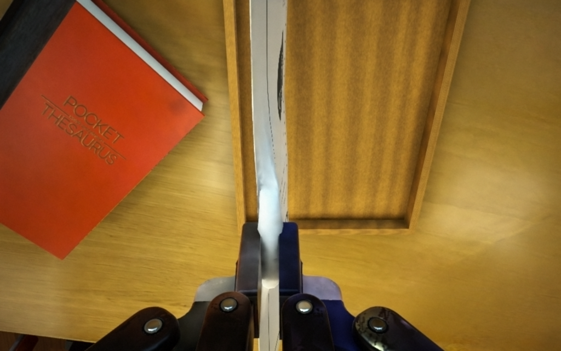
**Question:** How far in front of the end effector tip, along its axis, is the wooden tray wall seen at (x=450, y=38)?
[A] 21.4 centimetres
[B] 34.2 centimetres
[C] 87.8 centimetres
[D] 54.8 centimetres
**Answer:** A

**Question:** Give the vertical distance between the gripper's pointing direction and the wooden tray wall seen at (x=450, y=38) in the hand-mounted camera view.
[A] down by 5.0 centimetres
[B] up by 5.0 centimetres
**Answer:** B

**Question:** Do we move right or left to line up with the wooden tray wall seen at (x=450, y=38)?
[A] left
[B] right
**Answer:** B

